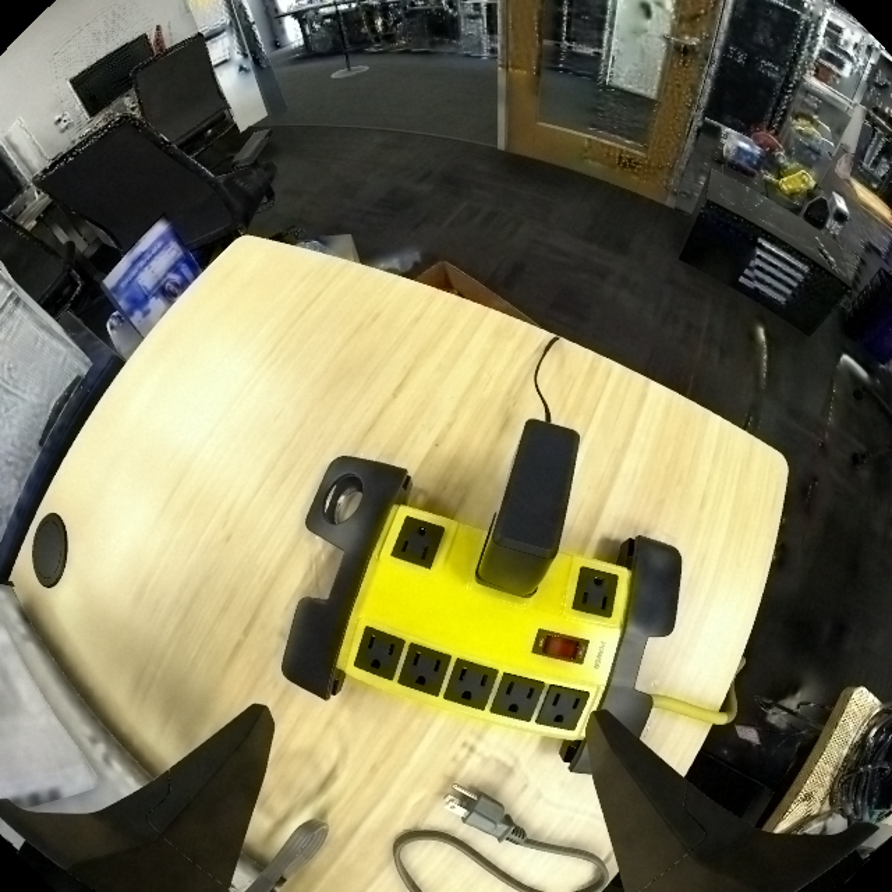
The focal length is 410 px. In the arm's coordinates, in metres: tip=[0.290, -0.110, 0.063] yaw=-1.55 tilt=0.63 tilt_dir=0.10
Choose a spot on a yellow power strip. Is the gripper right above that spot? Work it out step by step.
Yellow power strip: at (492, 661)
Spot straight below the gripper: (451, 663)
Gap right in the image: about 0.024 m
Gap up in the image: about 0.001 m
Image right, in the arm's axes = (cos(yaw), sin(yaw)) = (cos(-1.55), sin(-1.55)) = (0.021, -1.000)
Image up, in the arm's axes = (-sin(yaw), cos(yaw)) = (1.000, 0.021)
Move = gap right * image right + gap up * image up = 0.024 * (0.021, -1.000) + 0.001 * (1.000, 0.021) = (0.002, -0.024) m
New position = tip + move = (0.290, -0.110) + (0.002, -0.024) = (0.292, -0.134) m
Length of the move = sqrt(0.002^2 + (-0.024)^2) = 0.024 m
Lined up (within 0.02 m)? 0.024 >= 0.02, so no
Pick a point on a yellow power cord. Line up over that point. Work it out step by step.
Yellow power cord: at (669, 704)
Spot straight below the gripper: (451, 663)
Gap right in the image: about 0.146 m
Gap up in the image: about -0.046 m
Image right, in the arm's axes = (cos(yaw), sin(yaw)) = (cos(-1.55), sin(-1.55)) = (0.021, -1.000)
Image up, in the arm's axes = (-sin(yaw), cos(yaw)) = (1.000, 0.021)
Move = gap right * image right + gap up * image up = 0.146 * (0.021, -1.000) + (-0.046) * (1.000, 0.021) = (-0.043, -0.147) m
New position = tip + move = (0.290, -0.110) + (-0.043, -0.147) = (0.247, -0.257) m
Length of the move = sqrt((-0.043)^2 + (-0.147)^2) = 0.153 m
Already lined up (within 0.02 m)? 0.153 >= 0.02, so no
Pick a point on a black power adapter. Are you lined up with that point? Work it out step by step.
Black power adapter: at (551, 464)
Spot straight below the gripper: (451, 663)
Gap right in the image: about 0.052 m
Gap up in the image: about 0.100 m
Image right, in the arm's axes = (cos(yaw), sin(yaw)) = (cos(-1.55), sin(-1.55)) = (0.021, -1.000)
Image up, in the arm's axes = (-sin(yaw), cos(yaw)) = (1.000, 0.021)
Move = gap right * image right + gap up * image up = 0.052 * (0.021, -1.000) + 0.100 * (1.000, 0.021) = (0.101, -0.050) m
New position = tip + move = (0.290, -0.110) + (0.101, -0.050) = (0.391, -0.160) m
Length of the move = sqrt(0.101^2 + (-0.050)^2) = 0.113 m
Lined up (within 0.02 m)? 0.113 >= 0.02, so no
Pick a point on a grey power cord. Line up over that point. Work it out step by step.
Grey power cord: at (287, 856)
Spot straight below the gripper: (451, 663)
Gap right in the image: about -0.096 m
Gap up in the image: about -0.138 m
Image right, in the arm's axes = (cos(yaw), sin(yaw)) = (cos(-1.55), sin(-1.55)) = (0.021, -1.000)
Image up, in the arm's axes = (-sin(yaw), cos(yaw)) = (1.000, 0.021)
Move = gap right * image right + gap up * image up = -0.096 * (0.021, -1.000) + (-0.138) * (1.000, 0.021) = (-0.140, 0.093) m
New position = tip + move = (0.290, -0.110) + (-0.140, 0.093) = (0.150, -0.017) m
Length of the move = sqrt((-0.140)^2 + 0.093^2) = 0.168 m
Already lined up (within 0.02 m)? 0.168 >= 0.02, so no
